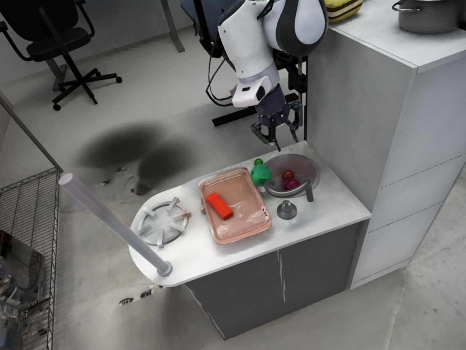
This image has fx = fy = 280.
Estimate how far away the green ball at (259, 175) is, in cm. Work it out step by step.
True span ≈ 5.7 cm
Edge pixels: (253, 182), (268, 167)
Apparent span = √((268 − 253)² + (182 − 167)²) = 21 px
Distance from the camera = focal length × true span / apparent span = 280 × 5.7 / 21 = 76.0 cm
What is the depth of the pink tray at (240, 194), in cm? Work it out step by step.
True span ≈ 14.6 cm
Edge pixels: (206, 213), (261, 195)
Apparent span = √((261 − 206)² + (213 − 195)²) = 58 px
Distance from the camera = focal length × true span / apparent span = 280 × 14.6 / 58 = 70.5 cm
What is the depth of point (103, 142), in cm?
200.6
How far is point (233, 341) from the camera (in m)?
0.974
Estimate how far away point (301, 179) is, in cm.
84.9
